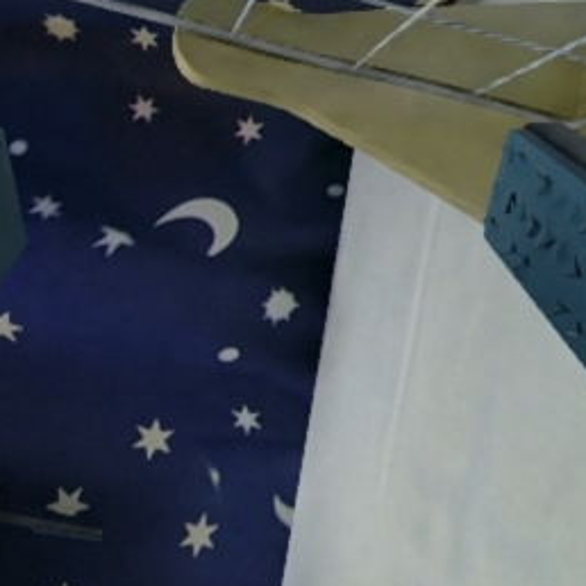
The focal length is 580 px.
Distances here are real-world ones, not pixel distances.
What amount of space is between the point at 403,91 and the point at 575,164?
17.8 centimetres

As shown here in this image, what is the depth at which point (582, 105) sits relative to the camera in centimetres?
26.6

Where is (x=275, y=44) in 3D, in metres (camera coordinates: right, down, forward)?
(-0.008, -0.099, 0.229)

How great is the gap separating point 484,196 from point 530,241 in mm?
180

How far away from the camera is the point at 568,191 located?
0.08m

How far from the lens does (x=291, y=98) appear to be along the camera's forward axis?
0.23 metres

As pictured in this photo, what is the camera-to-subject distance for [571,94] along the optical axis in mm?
268

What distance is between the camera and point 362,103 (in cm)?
23.9

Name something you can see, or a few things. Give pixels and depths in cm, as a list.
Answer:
- white wire grid rack (448, 144): 25.1 cm

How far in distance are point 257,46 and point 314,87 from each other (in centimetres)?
2.8

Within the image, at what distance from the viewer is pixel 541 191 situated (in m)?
0.08

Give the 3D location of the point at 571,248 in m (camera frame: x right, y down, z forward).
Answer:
(0.033, -0.005, 0.075)

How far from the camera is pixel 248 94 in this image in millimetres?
232

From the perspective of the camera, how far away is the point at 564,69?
0.876ft
